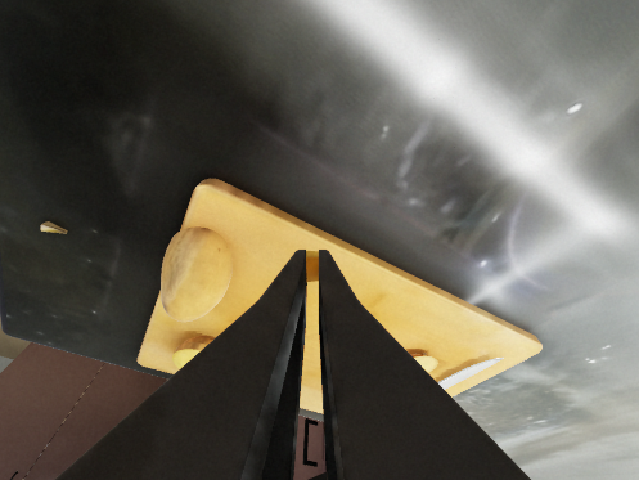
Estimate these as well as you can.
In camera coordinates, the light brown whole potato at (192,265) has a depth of 0.158 m.
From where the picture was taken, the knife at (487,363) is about 0.252 m away.
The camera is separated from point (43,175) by 0.160 m.
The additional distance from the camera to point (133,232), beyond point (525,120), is 0.048 m.
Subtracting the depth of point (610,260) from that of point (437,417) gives -0.166 m.
